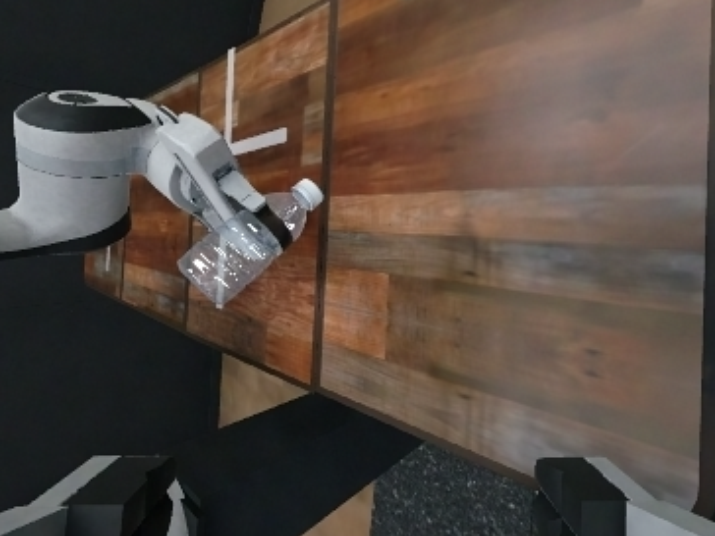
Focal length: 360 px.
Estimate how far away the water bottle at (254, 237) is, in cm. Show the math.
True size ≈ 13.6 cm
Edges: (196, 285), (304, 197)
Size in pixels = √((304 - 196)² + (285 - 197)²) = 139 px
Distance = focal length · true size / size in pixels = 360 · 13.6 / 139 = 35.2 cm
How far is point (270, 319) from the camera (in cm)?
61.2
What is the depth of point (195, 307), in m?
0.783
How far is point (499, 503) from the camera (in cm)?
104.3
